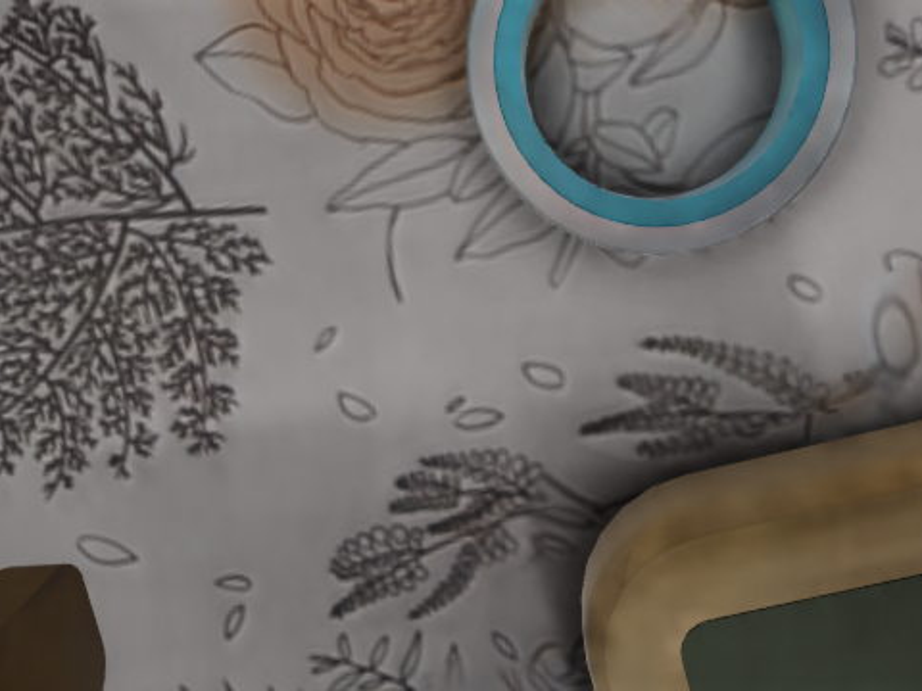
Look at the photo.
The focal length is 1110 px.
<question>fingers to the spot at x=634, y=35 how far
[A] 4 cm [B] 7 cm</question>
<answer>B</answer>
